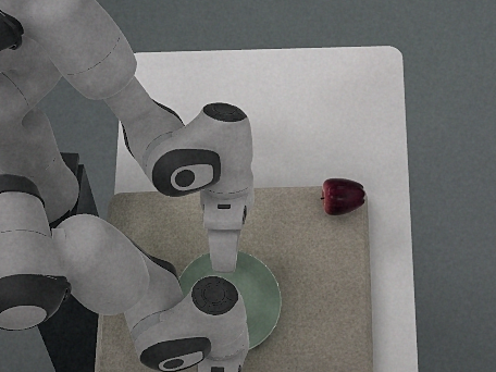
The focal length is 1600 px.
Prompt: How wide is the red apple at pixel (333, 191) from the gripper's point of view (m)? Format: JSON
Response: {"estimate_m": 0.08}

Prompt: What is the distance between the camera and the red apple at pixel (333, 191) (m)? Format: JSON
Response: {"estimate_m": 2.80}

